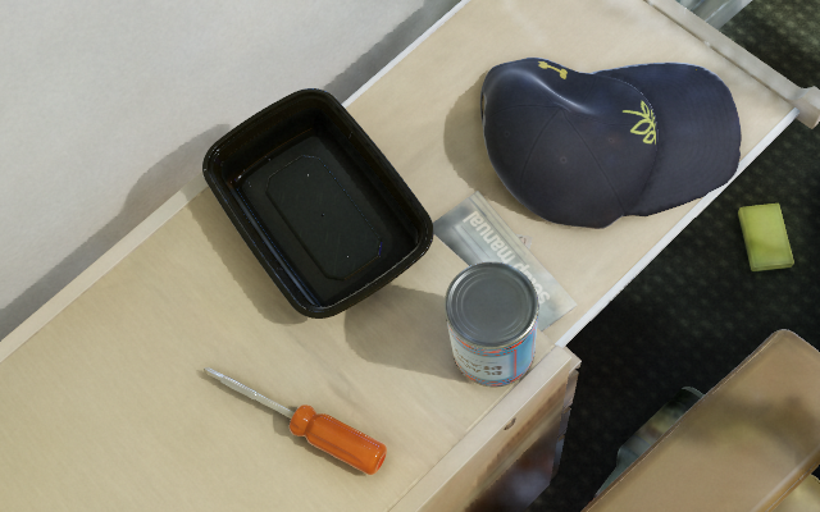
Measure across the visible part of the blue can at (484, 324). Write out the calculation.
Actual span: about 7.0 cm
Edge pixels: (447, 324), (536, 324)
Apparent span = 536 - 447 = 89 px
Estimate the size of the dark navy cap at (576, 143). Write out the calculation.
Actual span: about 25.1 cm
Edge pixels: (484, 140), (739, 149)
Apparent span = sqrt((739 - 484)^2 + (149 - 140)^2) = 255 px
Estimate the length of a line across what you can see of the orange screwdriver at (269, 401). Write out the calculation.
Actual span: about 18.9 cm
Edge pixels: (204, 367), (383, 463)
Apparent span = sqrt((383 - 204)^2 + (463 - 367)^2) = 203 px
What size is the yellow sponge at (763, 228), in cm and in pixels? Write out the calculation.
Actual span: about 11.7 cm
Edge pixels: (758, 204), (773, 270)
Apparent span = sqrt((773 - 758)^2 + (270 - 204)^2) = 68 px
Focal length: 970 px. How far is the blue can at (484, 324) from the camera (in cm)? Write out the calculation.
Distance from the camera = focal length * actual span / apparent span = 970 * 7.0 / 89 = 76.3 cm
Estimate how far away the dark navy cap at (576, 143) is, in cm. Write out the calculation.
Distance from the camera = focal length * actual span / apparent span = 970 * 25.1 / 255 = 95.5 cm
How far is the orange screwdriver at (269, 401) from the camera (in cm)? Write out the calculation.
Distance from the camera = focal length * actual span / apparent span = 970 * 18.9 / 203 = 90.3 cm
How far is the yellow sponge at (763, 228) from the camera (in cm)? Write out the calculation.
Distance from the camera = focal length * actual span / apparent span = 970 * 11.7 / 68 = 166.9 cm
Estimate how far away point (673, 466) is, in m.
0.854
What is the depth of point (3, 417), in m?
0.900
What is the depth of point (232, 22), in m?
1.000
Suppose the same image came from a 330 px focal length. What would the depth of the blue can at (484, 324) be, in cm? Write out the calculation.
Distance from the camera = focal length * actual span / apparent span = 330 * 7.0 / 89 = 26.0 cm
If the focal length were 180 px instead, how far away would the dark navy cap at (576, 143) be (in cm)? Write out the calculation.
Distance from the camera = focal length * actual span / apparent span = 180 * 25.1 / 255 = 17.7 cm
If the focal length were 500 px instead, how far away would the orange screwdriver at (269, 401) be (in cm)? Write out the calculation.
Distance from the camera = focal length * actual span / apparent span = 500 * 18.9 / 203 = 46.6 cm
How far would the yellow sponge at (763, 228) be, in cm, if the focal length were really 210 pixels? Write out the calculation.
Distance from the camera = focal length * actual span / apparent span = 210 * 11.7 / 68 = 36.1 cm
